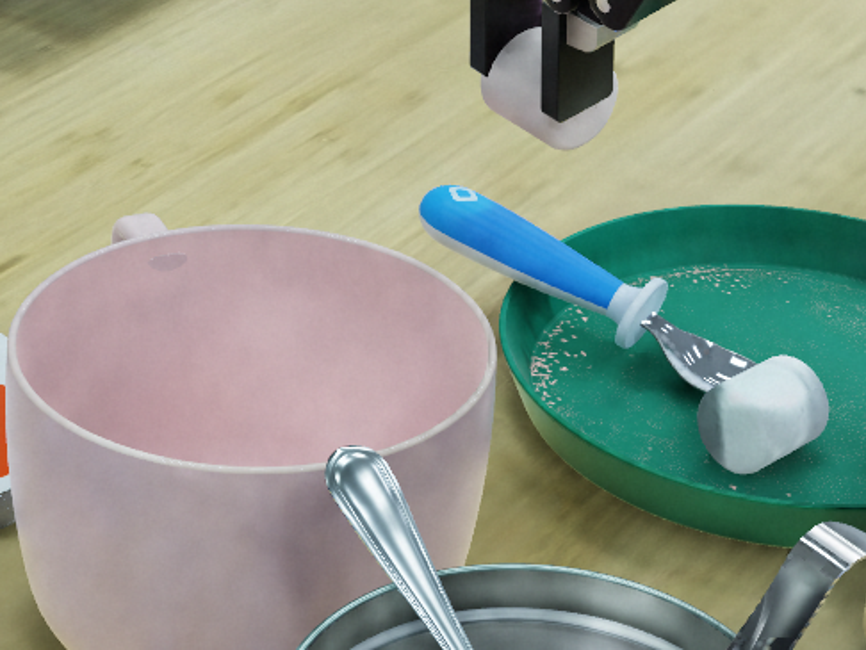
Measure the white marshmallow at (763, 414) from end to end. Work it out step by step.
Physical span ≈ 4.0 cm
Endpoints: (704, 444), (823, 385)
Apparent span = sqrt((823 - 704)^2 + (444 - 385)^2) = 133 px
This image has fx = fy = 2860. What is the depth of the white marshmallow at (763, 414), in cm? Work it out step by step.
Depth = focal length * physical span / apparent span = 2860 * 4.0 / 133 = 86.0 cm
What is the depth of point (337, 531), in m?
0.70
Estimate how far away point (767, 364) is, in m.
0.86
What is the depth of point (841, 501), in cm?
84.9
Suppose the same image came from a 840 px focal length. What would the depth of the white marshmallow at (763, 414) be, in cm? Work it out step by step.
Depth = focal length * physical span / apparent span = 840 * 4.0 / 133 = 25.3 cm
